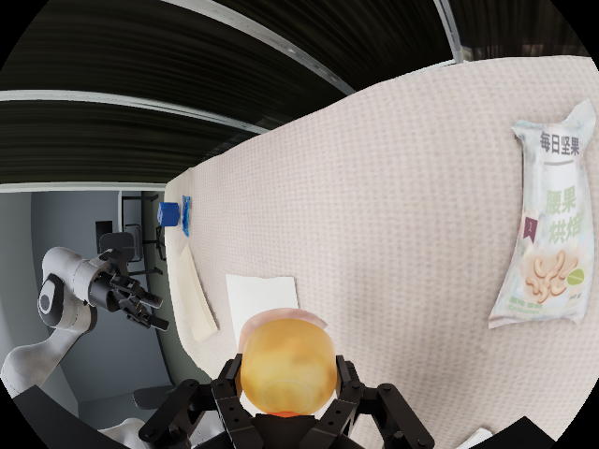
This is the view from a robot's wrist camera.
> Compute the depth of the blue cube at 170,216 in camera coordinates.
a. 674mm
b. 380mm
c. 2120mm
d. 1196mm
a
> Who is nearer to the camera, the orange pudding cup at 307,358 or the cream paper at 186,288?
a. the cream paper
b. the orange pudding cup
b
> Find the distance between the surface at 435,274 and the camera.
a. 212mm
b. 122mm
a
